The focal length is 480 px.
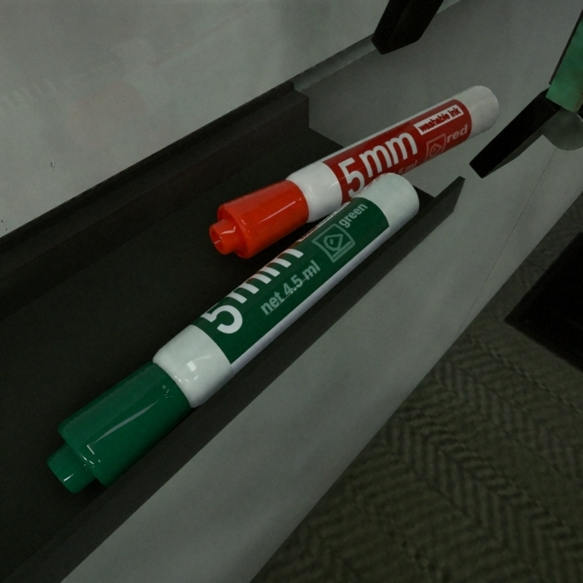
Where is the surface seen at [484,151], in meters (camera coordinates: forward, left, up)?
(0.159, -0.064, 0.046)

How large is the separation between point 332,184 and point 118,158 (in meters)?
0.067

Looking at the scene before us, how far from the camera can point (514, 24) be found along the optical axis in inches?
12.96

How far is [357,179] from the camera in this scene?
0.515 ft

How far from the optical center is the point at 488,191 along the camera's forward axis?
55.1 cm

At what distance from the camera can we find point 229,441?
37.0 cm

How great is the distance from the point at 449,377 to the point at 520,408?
16.2 centimetres

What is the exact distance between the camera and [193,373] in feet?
0.362

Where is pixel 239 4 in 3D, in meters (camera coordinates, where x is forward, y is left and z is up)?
(0.150, 0.016, 0.090)

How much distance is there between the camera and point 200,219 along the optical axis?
6.51 inches

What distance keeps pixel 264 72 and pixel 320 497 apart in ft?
2.995

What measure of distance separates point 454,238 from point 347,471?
2.017 ft

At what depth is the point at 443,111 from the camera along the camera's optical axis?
0.574ft

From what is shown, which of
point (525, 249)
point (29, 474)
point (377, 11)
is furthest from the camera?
point (525, 249)

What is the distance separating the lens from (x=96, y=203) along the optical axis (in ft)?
0.488

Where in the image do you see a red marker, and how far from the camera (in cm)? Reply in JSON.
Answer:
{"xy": [410, 142], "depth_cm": 16.6}

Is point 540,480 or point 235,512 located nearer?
point 235,512

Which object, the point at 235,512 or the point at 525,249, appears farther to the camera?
the point at 525,249
